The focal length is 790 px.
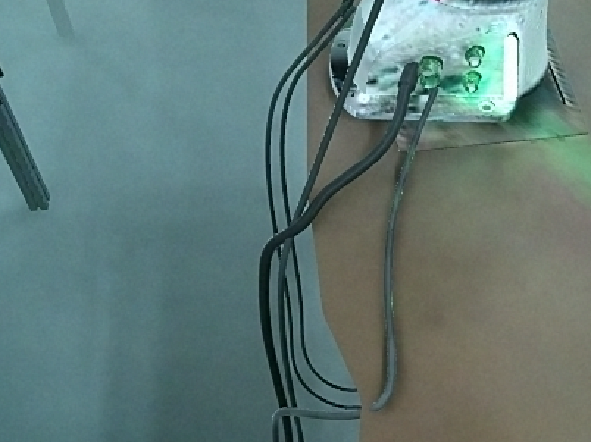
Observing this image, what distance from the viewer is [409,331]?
0.61 m

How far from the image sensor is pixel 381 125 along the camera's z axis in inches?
30.34

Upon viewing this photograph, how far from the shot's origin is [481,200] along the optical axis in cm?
69.8

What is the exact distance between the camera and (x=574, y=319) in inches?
24.04

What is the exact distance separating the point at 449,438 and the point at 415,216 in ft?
0.69

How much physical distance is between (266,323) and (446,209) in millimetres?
239

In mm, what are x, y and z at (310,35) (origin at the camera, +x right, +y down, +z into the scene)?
(18, -205, 873)

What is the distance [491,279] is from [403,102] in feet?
0.61

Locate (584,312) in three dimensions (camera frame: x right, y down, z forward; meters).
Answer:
(0.228, 0.072, 0.614)

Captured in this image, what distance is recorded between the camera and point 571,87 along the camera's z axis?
0.78 metres

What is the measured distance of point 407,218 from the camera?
27.20 inches

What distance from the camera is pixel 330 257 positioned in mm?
668

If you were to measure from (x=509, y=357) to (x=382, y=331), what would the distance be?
0.10 metres

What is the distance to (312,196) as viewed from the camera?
0.72m

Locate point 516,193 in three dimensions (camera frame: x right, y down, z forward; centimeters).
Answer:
(19.9, -2.5, 70.1)

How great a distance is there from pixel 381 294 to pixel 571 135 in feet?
0.85

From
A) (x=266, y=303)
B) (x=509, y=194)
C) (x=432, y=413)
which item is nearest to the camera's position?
(x=432, y=413)

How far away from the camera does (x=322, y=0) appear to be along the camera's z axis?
36.02 inches

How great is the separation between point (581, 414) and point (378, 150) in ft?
0.91

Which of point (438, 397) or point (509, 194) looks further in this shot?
point (509, 194)

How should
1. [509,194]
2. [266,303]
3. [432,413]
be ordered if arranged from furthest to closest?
[266,303], [509,194], [432,413]

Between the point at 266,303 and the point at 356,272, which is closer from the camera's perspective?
the point at 356,272

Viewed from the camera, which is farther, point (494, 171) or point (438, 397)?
point (494, 171)
